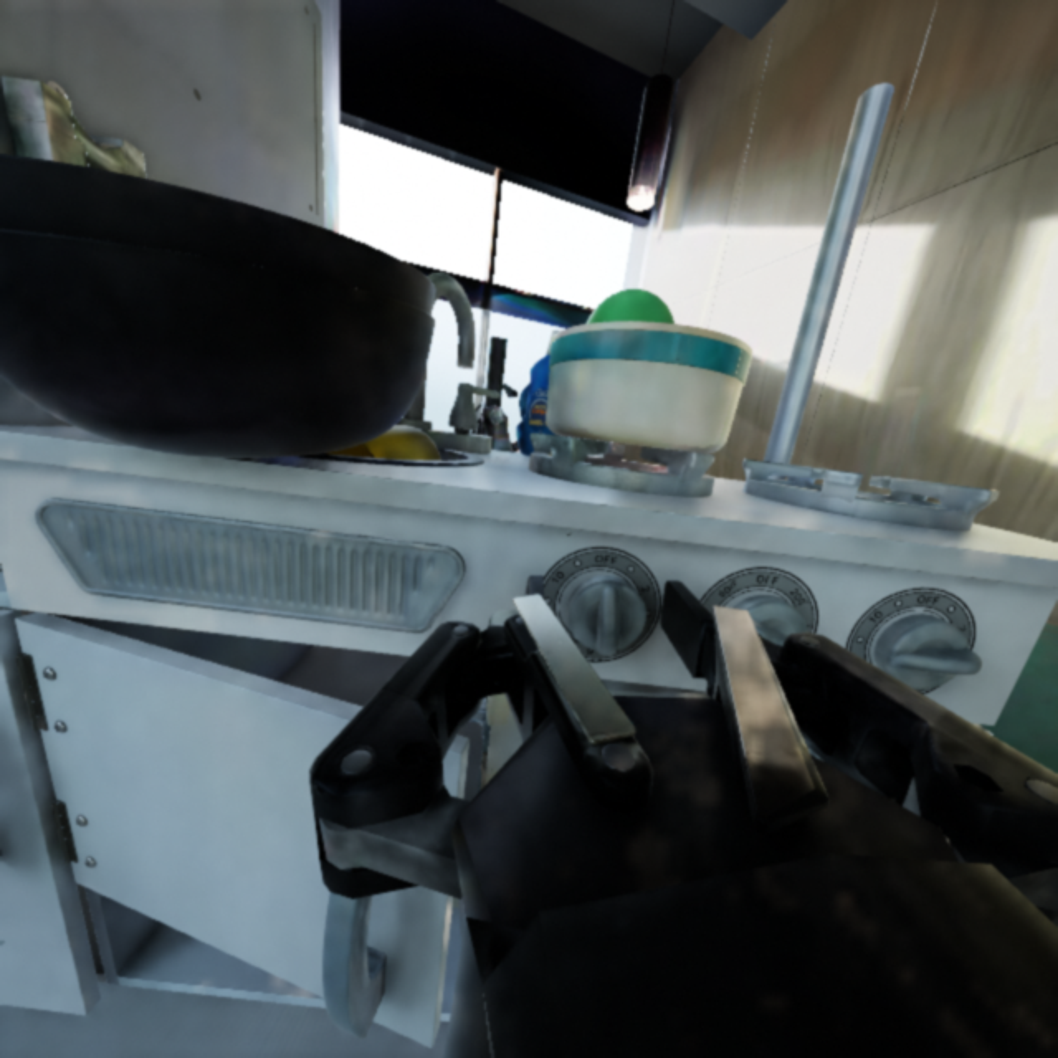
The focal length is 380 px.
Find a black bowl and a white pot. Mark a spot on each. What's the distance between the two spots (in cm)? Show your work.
Black bowl: pixel (138, 377), depth: about 11.4 cm
White pot: pixel (671, 397), depth: about 19.9 cm
Difference in the image plane: about 19.3 cm
Depth difference = 19.9 - 11.4 = 8.5 cm
Distance = sqrt(difference in the image plane^2 + depth difference^2) = sqrt(19.3^2 + 8.5^2) = 21.1 cm
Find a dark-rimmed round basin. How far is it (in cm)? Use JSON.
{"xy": [453, 457], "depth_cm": 32.1}
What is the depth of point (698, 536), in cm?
16.6
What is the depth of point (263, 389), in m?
0.128
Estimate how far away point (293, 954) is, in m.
0.199
